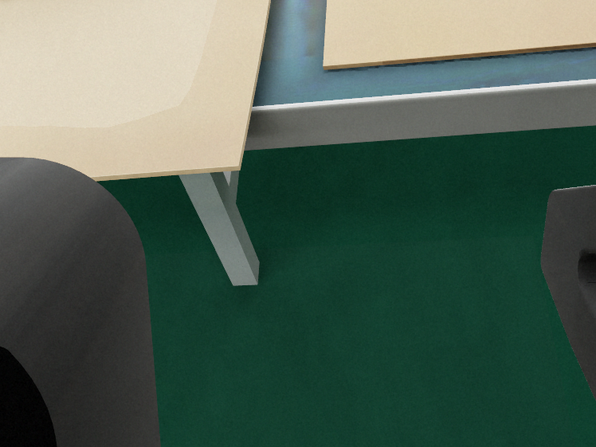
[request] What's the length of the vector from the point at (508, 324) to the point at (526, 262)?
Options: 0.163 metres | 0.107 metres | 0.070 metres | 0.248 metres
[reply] 0.107 metres
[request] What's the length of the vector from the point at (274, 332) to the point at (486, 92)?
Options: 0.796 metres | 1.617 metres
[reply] 0.796 metres
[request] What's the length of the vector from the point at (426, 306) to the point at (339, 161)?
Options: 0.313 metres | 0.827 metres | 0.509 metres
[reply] 0.313 metres
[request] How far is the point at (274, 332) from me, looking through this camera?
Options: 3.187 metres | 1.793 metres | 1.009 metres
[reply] 1.009 metres
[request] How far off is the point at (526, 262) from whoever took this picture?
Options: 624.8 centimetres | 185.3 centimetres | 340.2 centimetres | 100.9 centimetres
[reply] 100.9 centimetres
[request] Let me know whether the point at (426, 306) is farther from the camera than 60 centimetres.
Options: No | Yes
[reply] Yes
